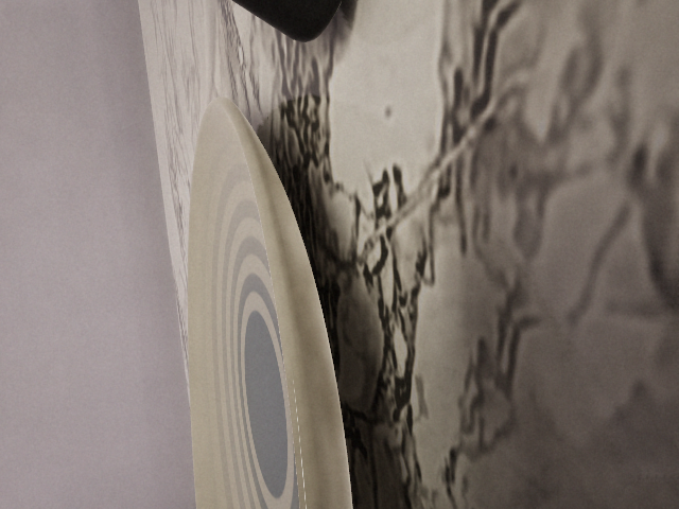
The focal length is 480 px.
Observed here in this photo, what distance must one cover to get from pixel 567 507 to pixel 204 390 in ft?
0.61

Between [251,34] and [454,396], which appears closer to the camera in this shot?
[454,396]

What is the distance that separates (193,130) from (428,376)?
0.674 feet

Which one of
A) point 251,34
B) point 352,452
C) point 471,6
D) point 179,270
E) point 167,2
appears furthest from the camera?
point 179,270

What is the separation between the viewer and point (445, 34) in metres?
0.07

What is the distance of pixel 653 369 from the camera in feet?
0.17

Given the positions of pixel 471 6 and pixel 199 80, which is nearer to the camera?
pixel 471 6

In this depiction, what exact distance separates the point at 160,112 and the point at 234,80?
0.20m

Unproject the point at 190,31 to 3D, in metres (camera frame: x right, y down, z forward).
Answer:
(-0.070, -0.105, 0.224)

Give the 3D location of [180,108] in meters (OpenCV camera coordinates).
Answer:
(-0.091, -0.084, 0.274)

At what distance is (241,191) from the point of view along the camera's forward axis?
6.43 inches

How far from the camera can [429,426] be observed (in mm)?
95

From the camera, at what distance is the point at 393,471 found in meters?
0.11

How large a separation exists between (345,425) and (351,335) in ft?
0.10

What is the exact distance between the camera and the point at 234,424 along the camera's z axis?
198mm

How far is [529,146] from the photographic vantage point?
63 mm

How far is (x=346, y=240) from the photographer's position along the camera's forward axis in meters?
0.12
